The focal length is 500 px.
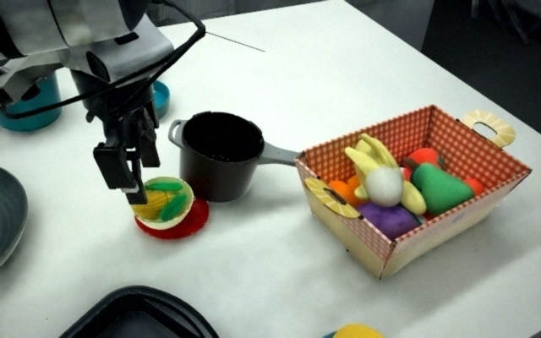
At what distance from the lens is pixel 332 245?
2.196ft

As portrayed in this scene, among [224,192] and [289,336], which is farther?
[224,192]

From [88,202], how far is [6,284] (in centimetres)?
15.2

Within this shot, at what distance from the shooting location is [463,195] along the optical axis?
621 millimetres

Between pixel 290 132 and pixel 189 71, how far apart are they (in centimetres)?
26.5

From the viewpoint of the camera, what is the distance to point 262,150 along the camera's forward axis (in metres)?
0.686

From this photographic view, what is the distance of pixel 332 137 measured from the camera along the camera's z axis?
33.55 inches

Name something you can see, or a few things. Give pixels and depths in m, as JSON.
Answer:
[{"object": "black pot", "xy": [219, 152], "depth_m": 0.775}, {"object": "yellow plush banana", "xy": [381, 164], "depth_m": 0.648}]

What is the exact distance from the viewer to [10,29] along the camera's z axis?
33.5 cm

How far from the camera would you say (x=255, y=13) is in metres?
1.209

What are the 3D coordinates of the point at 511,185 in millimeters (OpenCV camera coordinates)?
(321, 22, 664)

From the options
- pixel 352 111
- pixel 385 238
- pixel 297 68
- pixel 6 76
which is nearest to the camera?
pixel 6 76

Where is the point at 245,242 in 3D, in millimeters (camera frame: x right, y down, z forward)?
(-33, 98, 662)

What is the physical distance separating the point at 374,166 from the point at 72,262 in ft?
1.306

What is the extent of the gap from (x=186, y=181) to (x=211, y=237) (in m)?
0.091

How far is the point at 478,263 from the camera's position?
664 millimetres

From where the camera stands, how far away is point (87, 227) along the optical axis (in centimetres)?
66.2

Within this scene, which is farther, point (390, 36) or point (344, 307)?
point (390, 36)
